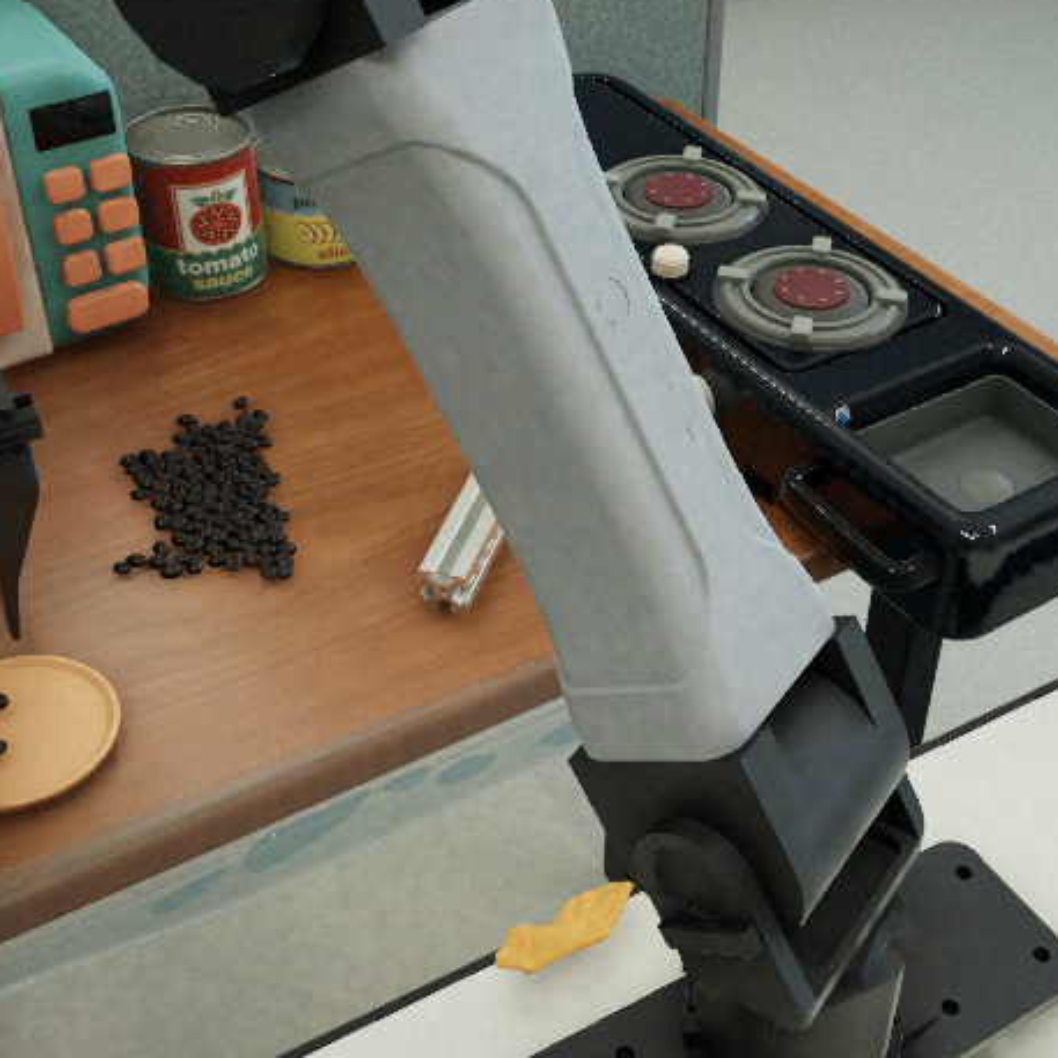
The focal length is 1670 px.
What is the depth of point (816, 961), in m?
0.477
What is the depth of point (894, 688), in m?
1.019
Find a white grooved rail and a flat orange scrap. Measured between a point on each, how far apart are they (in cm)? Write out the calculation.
White grooved rail: at (454, 552), depth ≈ 71.7 cm
Flat orange scrap: at (598, 910), depth ≈ 57.8 cm
Difference in the image plane ≈ 13.7 cm
Depth difference = 71.7 - 57.8 = 13.9 cm
Total distance = sqrt(difference in the image plane^2 + depth difference^2) = sqrt(13.7^2 + 13.9^2) = 19.5 cm
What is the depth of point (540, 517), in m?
0.432
